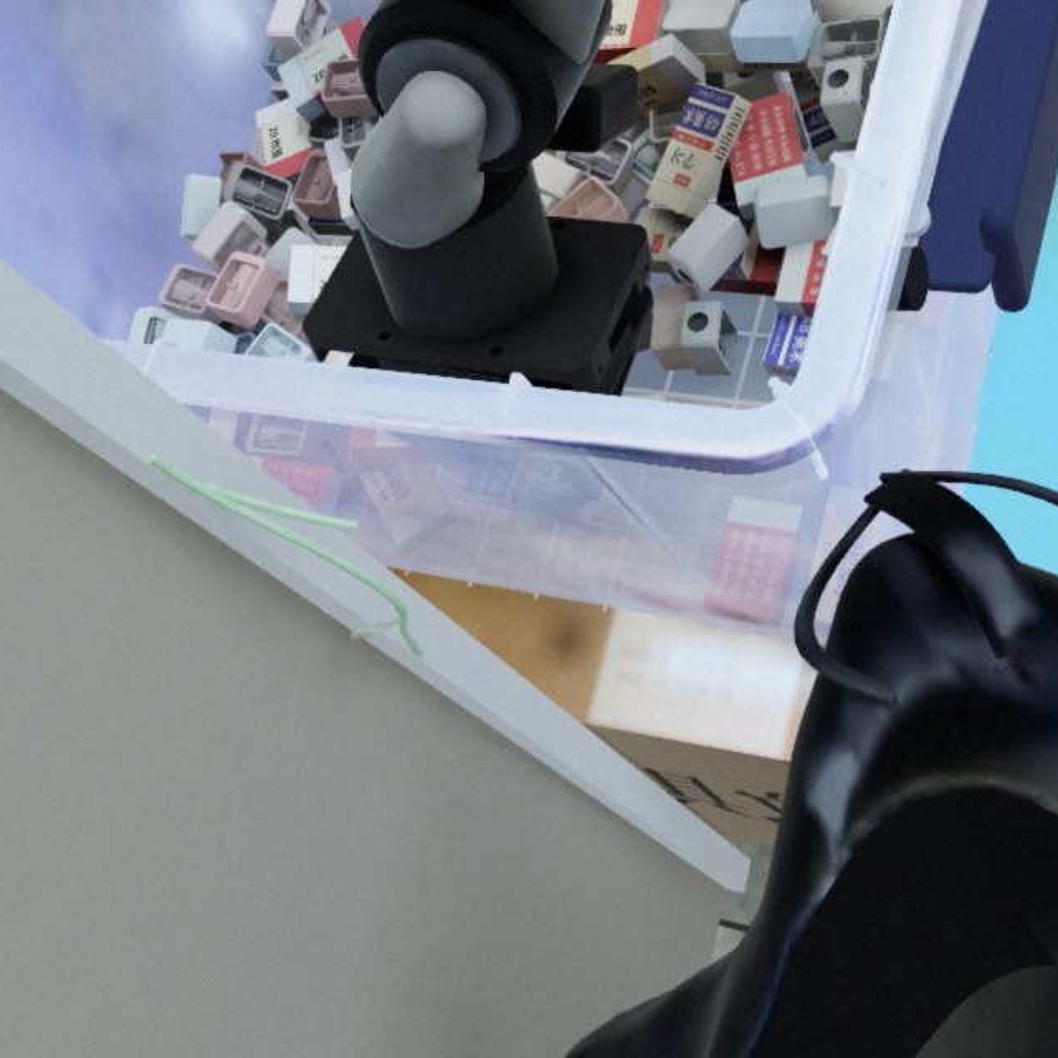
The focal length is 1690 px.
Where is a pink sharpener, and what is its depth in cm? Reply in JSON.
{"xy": [230, 228], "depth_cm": 72.9}
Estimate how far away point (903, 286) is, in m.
0.416
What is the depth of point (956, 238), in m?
0.430
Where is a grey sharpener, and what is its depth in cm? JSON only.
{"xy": [700, 334], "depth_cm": 63.9}
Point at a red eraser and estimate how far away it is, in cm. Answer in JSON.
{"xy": [781, 146], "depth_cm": 64.8}
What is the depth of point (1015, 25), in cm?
44.5
